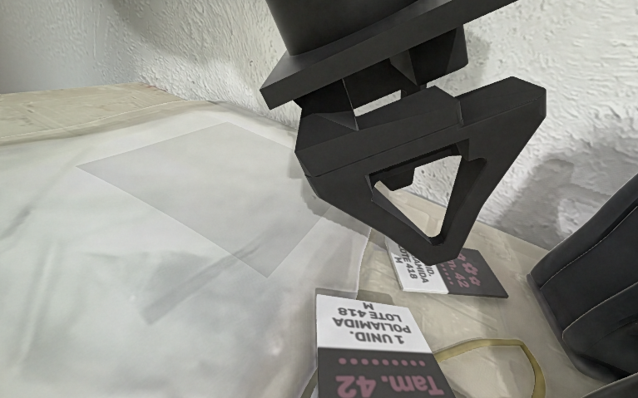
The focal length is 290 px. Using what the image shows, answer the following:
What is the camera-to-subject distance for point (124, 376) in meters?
0.08

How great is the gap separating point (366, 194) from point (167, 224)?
93mm

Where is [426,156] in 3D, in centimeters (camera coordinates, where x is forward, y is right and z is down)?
(9.2, 3.4, -1.3)

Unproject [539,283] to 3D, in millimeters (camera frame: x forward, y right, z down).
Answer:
(175, 132, 51)

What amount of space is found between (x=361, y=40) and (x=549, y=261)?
17.7 centimetres

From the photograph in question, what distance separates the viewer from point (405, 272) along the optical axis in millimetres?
161

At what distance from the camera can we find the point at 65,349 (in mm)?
86

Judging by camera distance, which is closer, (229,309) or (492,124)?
(492,124)

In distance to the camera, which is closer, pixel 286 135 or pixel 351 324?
pixel 351 324

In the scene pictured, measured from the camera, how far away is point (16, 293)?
0.10 m

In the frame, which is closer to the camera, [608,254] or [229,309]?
[229,309]

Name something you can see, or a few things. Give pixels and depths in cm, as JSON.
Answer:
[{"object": "yellow rubber band", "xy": [446, 353], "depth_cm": 12.7}, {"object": "clear plastic bag", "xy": [272, 200], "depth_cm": 17.1}]

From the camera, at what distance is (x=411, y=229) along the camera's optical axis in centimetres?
11.5

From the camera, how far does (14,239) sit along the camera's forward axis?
0.358ft

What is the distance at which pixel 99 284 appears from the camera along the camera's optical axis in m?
0.10

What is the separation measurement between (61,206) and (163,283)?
0.06 m

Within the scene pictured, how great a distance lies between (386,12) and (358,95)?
7.4 cm

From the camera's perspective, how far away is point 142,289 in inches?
4.12
